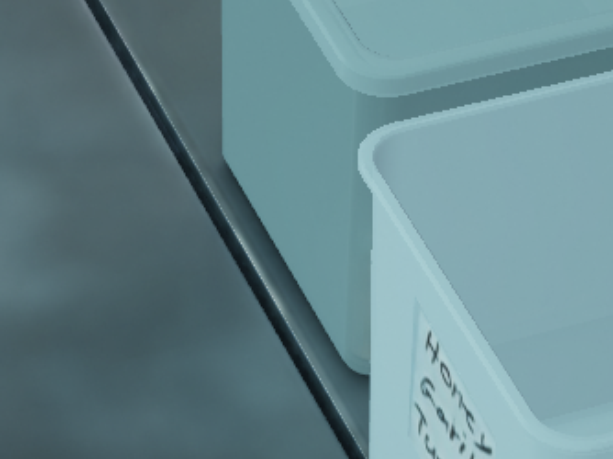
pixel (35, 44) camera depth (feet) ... 8
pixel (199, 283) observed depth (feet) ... 7
